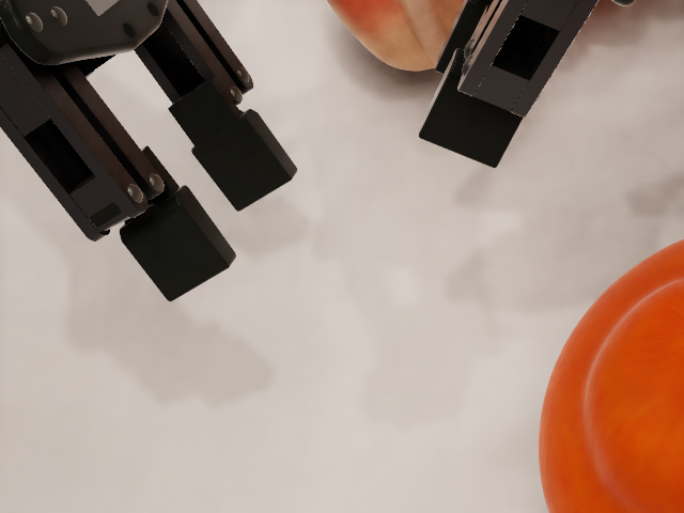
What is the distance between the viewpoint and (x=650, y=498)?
285mm

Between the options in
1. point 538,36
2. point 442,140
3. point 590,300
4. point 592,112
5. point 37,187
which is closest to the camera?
point 538,36

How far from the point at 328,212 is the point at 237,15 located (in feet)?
0.271

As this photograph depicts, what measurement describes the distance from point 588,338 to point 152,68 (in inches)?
5.81

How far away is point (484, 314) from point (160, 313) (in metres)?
0.093

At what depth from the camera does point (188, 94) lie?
404 mm

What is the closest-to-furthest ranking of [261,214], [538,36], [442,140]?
[538,36] < [442,140] < [261,214]

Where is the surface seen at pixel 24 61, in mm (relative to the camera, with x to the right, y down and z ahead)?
(-66, -40, 337)

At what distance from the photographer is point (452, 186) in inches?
16.62

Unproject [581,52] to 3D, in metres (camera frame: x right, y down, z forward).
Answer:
(0.063, -0.053, 0.427)

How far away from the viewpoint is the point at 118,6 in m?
0.368

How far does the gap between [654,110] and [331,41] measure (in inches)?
4.00

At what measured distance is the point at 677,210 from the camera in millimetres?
392

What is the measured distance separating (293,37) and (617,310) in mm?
188

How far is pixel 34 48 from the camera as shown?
1.094ft

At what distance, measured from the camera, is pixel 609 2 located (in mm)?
431

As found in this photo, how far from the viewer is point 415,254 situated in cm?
41.6

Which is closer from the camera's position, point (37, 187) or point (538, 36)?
point (538, 36)

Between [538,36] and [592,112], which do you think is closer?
[538,36]

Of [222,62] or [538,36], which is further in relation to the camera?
[222,62]

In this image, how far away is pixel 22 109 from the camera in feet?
1.121

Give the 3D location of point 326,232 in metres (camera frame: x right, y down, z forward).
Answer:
(-0.004, -0.006, 0.431)
